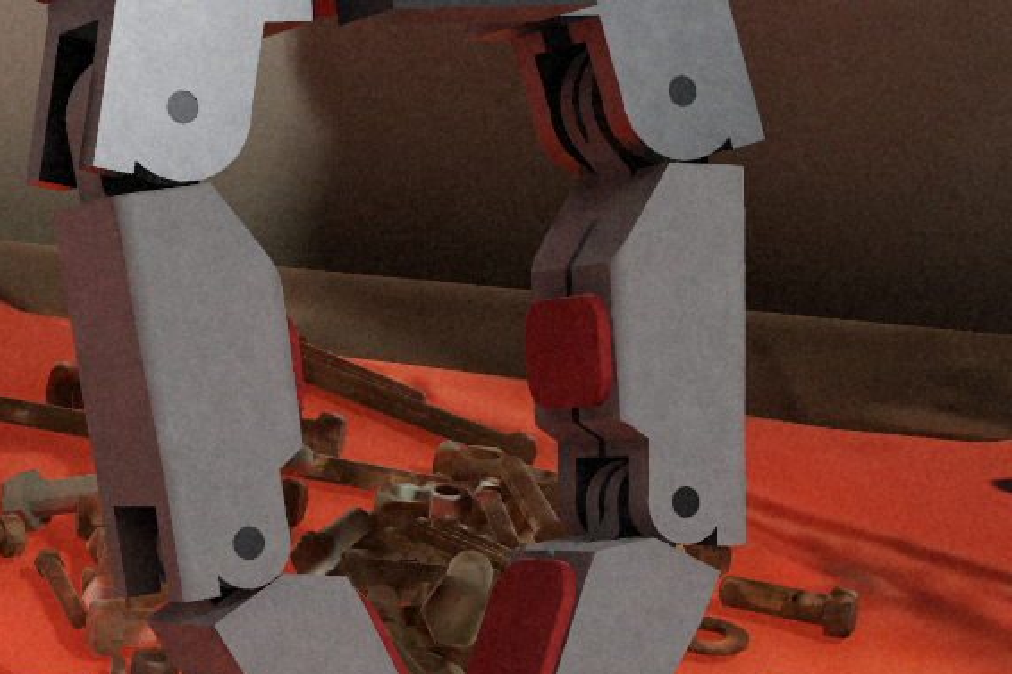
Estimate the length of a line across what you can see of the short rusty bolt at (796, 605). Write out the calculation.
Actual size ≈ 3.2 cm
Edge pixels: (718, 593), (858, 616)
Apparent size = √((858 − 718)² + (616 − 593)²) = 142 px
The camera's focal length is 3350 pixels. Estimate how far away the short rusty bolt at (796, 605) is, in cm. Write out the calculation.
Depth = focal length × actual size / apparent size = 3350 × 3.2 / 142 = 75.5 cm
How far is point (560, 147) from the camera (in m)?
0.653
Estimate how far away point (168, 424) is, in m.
0.583
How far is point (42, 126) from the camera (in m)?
0.609
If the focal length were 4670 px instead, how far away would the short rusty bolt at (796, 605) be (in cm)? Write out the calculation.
Depth = focal length × actual size / apparent size = 4670 × 3.2 / 142 = 105.2 cm
